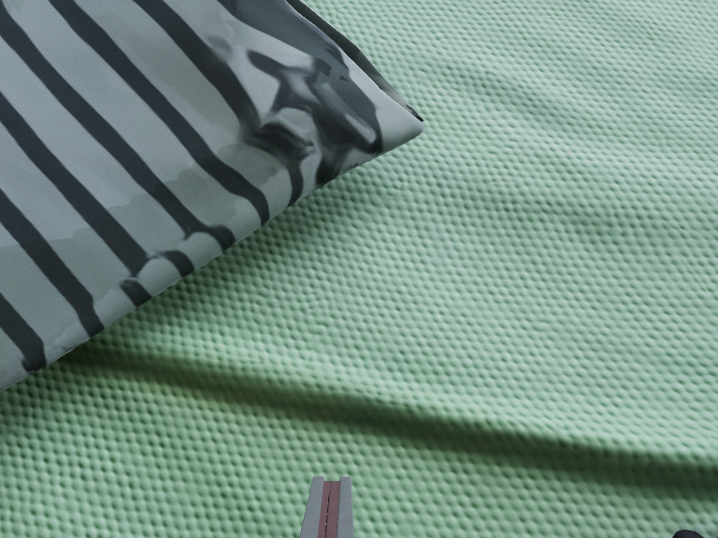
[request] What's the depth to point [13, 214] (centimeters)? Roughly is fine.
[reply] roughly 31 centimetres
[request] Roughly how far is point [35, 79] from point [123, 279] in the actual scene (centimeters)? Roughly is fine.
[reply] roughly 11 centimetres
[request] distance from camera to point [117, 132] (centimeters)? Roughly is fine.
[reply] roughly 32 centimetres
[request] i need the depth for point [259, 174]
Answer in centimeters. Roughly is fine.
[reply] roughly 34 centimetres
[request] Give me the direct distance from point [266, 162] to point [13, 214]. Answer in centimeters. Roughly is fine.
[reply] roughly 13 centimetres
[request] What's the distance from my viewpoint to point [123, 279] (centimeters)? Roughly is fine.
[reply] roughly 32 centimetres
